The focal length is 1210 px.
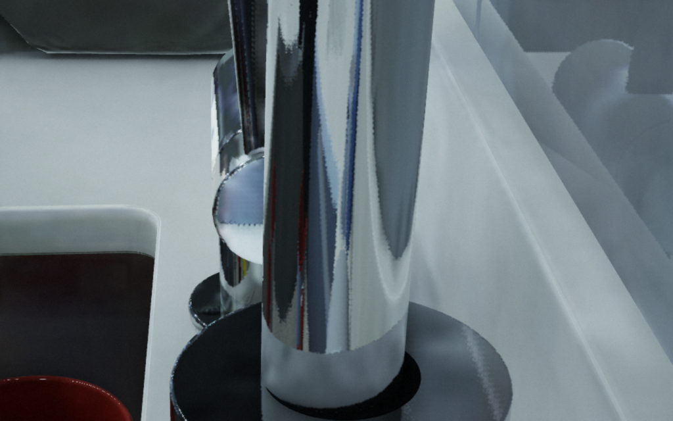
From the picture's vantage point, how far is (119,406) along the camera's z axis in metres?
0.46

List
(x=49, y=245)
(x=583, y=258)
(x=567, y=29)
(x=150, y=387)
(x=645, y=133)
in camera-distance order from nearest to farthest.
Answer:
(x=645, y=133) → (x=583, y=258) → (x=567, y=29) → (x=150, y=387) → (x=49, y=245)

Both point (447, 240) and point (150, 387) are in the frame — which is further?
point (150, 387)

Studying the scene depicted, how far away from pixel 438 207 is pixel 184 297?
11.2 centimetres

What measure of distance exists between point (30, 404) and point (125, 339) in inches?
1.99

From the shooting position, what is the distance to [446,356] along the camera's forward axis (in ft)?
0.65

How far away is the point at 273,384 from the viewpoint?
7.33 inches

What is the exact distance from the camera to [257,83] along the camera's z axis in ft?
1.07

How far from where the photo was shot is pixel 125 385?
0.53 m

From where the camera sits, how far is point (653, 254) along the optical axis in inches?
8.57

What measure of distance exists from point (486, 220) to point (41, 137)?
12.16 inches

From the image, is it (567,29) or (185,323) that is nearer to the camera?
(567,29)

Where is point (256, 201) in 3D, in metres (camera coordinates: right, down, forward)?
(-0.022, -0.002, 0.340)

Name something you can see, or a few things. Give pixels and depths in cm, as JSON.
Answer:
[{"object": "faucet", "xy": [354, 219], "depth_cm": 16.7}]

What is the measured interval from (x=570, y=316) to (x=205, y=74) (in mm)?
427

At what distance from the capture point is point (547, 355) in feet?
0.79

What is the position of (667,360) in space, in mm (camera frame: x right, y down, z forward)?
(57, 26, 211)

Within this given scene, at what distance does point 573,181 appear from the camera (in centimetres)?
26.6
